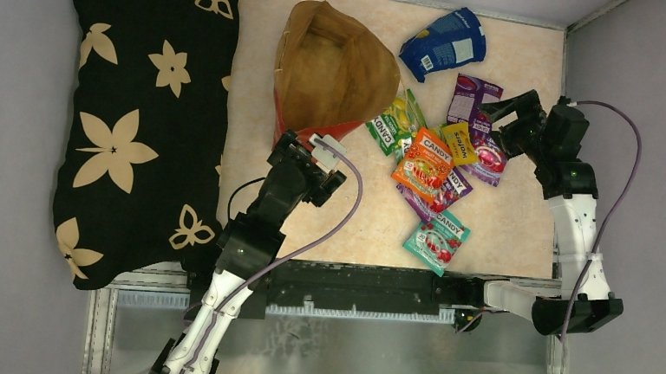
Query: Which is farther from the spot the photo was taken from, the blue bag located at 466,39 or the point at 354,22? Return JSON.
Result: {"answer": "blue bag located at 466,39"}
Query: How far into the scene is the purple snack bag located at 447,196, counting from the camera, in cm? Round it. Return JSON.
Result: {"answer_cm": 117}
Query: The teal snack bag located at 428,247 is less than 50 centimetres from camera, true? Return JSON.
Result: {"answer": false}
Query: What's the spatial distance between the point at 432,266 and the point at 319,298, in cm? Round it. Return JSON.
Result: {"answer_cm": 30}
Query: Need depth of the green snack bag located at 408,138 from the camera. I need it in cm. Round it. Return JSON.
Result: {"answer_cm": 116}
Query: What distance is there between the point at 378,72 and the teal snack bag located at 428,247, in cm? Round it. Return JSON.
Result: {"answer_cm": 46}
